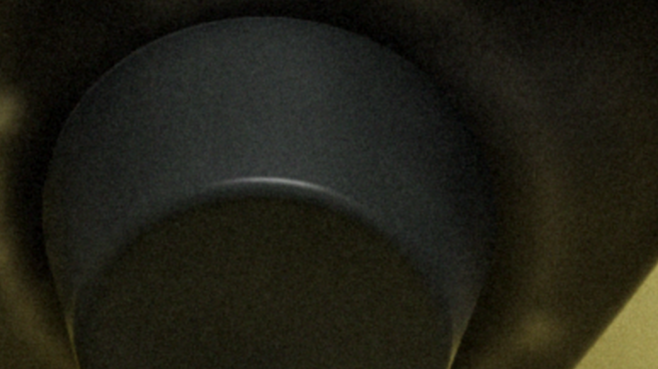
<question>Say the depth of the spot at pixel [116, 218]. [m] A rough figure will do.</question>
<answer>0.11</answer>
<question>distance from camera to the spot at pixel [267, 271], in m? A rough figure will do.</question>
<answer>0.11</answer>
<question>is the spot at pixel [458, 17] further away than 0.05 metres from cam
Yes or no?</question>
<answer>Yes.</answer>
